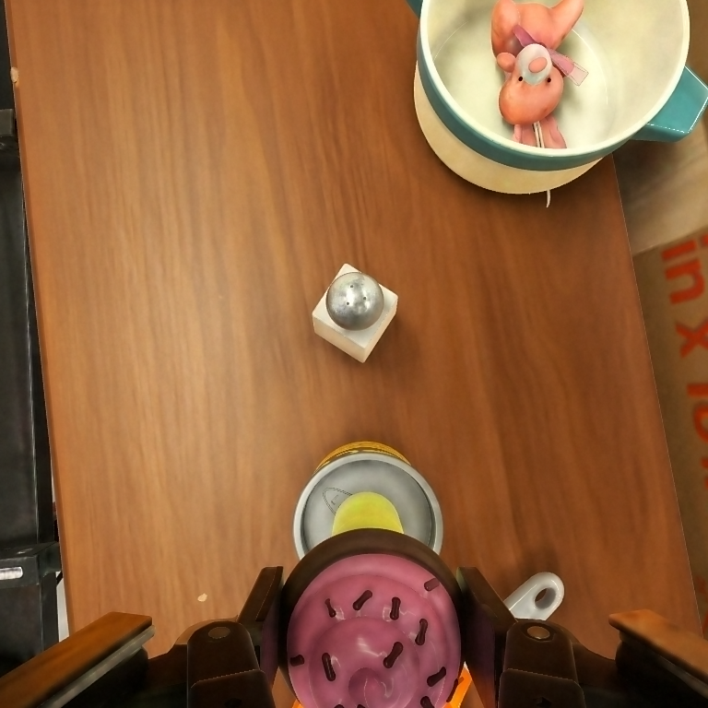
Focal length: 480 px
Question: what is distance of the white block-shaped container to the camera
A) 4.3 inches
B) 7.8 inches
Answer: B) 7.8 inches

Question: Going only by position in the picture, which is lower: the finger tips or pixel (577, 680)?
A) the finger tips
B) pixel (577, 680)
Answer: B) pixel (577, 680)

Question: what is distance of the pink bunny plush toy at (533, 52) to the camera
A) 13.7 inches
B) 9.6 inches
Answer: B) 9.6 inches

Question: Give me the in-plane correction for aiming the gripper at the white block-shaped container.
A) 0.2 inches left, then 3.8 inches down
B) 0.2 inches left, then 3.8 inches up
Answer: B) 0.2 inches left, then 3.8 inches up

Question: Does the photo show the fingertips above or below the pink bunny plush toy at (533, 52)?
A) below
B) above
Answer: A) below

